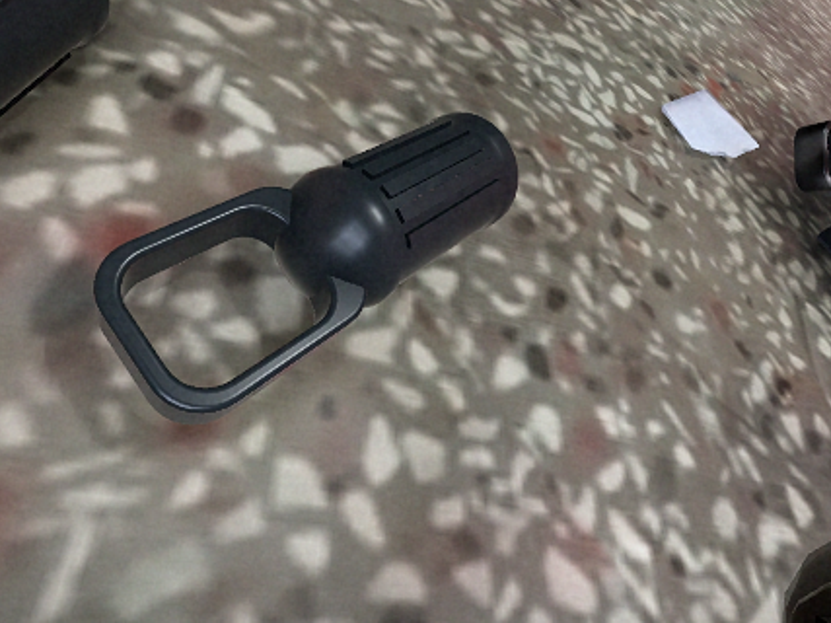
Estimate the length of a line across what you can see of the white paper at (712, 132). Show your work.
True span: about 3.3 cm
Opposite edges: (681, 97), (735, 157)
Apparent span = sqrt((735 - 681)^2 + (157 - 97)^2) = 81 px
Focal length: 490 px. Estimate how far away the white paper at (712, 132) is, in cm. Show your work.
Distance from the camera = focal length * true span / apparent span = 490 * 3.3 / 81 = 20.0 cm
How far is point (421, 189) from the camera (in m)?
0.087
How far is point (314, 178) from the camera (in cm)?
8.3
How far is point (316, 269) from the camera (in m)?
0.081
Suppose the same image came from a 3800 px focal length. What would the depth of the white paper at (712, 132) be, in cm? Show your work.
Distance from the camera = focal length * true span / apparent span = 3800 * 3.3 / 81 = 154.8 cm
